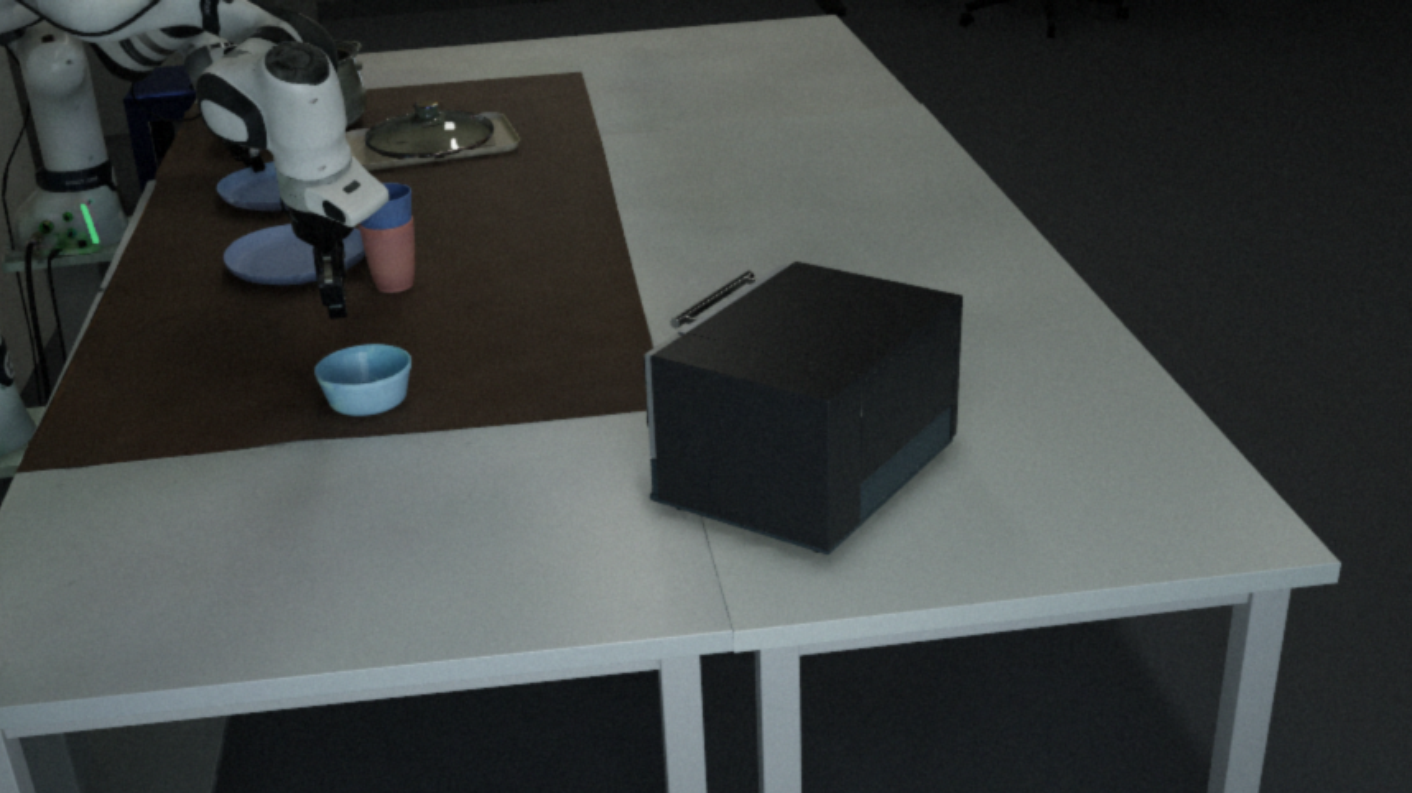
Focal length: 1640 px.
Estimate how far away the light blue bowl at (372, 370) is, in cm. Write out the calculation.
Real size ≈ 11.2 cm
Edge pixels: (315, 380), (407, 380)
Apparent size = 407 - 315 = 92 px
Distance = focal length × real size / apparent size = 1640 × 11.2 / 92 = 199.7 cm
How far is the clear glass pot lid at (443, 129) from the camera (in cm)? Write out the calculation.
Real size ≈ 22.8 cm
Edge pixels: (370, 129), (493, 129)
Apparent size = 493 - 370 = 123 px
Distance = focal length × real size / apparent size = 1640 × 22.8 / 123 = 304.0 cm
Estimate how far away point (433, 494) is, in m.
1.852
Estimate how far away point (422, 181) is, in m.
2.817
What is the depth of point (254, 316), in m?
2.337
